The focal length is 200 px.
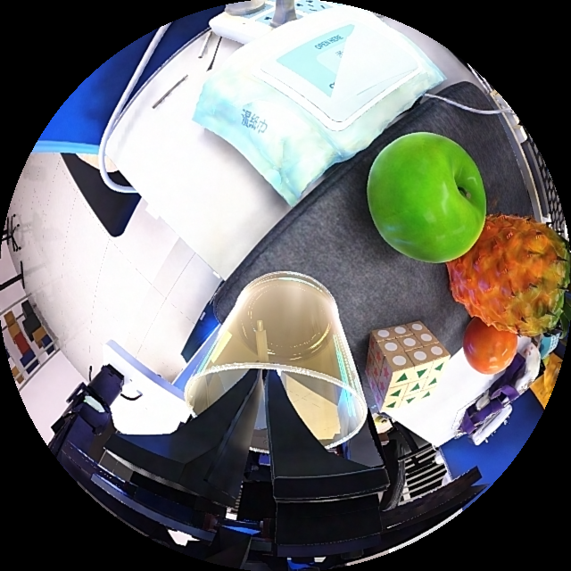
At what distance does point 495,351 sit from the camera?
111 mm

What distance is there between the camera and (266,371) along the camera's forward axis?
9.8 cm

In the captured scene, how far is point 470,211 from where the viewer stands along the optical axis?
0.201ft

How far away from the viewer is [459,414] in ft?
1.02

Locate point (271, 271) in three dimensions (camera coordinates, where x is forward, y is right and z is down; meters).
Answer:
(0.149, -0.010, -0.010)

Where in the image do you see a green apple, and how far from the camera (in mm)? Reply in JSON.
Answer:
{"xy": [423, 188], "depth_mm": 65}

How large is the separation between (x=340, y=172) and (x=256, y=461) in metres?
0.23

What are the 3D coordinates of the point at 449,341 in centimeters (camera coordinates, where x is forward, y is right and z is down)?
(17.9, 20.2, 6.9)

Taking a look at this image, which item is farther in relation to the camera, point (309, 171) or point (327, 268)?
point (327, 268)

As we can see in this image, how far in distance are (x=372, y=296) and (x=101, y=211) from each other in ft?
2.54

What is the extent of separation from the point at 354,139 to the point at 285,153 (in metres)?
0.04

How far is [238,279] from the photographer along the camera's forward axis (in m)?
0.15

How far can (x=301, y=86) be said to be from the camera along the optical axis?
78 mm

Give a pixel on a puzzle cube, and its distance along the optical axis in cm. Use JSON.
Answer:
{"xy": [392, 379], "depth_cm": 12.1}

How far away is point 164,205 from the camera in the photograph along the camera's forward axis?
0.16 m

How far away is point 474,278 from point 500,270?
2.6 cm

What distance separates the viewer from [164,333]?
1.16 metres

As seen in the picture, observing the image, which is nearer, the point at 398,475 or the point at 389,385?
the point at 389,385

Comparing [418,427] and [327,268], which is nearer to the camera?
[327,268]
